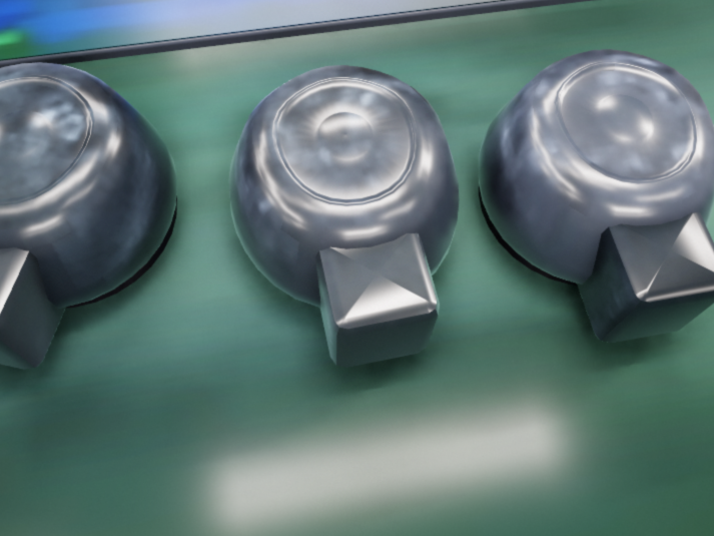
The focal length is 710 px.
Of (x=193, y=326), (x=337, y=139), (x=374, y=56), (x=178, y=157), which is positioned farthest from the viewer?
(x=374, y=56)

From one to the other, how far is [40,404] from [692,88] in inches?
9.11

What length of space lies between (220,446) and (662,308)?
13.9 centimetres

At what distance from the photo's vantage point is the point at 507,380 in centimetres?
23.3

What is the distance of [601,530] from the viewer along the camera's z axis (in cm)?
21.4

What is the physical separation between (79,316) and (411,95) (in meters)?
0.132

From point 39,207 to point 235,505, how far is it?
0.104m

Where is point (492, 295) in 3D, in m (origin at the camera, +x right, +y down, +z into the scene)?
(0.047, 0.009, 0.246)

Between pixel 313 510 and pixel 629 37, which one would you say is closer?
pixel 313 510

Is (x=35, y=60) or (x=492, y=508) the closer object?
(x=492, y=508)

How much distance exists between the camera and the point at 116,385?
9.01 inches

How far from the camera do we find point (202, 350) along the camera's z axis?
23.5 centimetres

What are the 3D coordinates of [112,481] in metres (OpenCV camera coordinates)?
(-0.074, 0.065, 0.216)

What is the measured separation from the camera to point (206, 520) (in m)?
0.212

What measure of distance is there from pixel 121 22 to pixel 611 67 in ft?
0.625

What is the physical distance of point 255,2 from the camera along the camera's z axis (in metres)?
0.294

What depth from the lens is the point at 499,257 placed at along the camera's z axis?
25.2cm

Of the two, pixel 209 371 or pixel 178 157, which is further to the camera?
pixel 178 157

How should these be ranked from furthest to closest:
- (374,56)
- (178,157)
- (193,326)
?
(374,56) > (178,157) > (193,326)

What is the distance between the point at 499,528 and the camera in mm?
214

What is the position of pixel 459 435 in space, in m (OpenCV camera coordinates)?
(0.032, 0.053, 0.225)

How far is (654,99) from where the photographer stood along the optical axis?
0.737ft

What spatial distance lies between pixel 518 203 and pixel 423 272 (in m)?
0.048
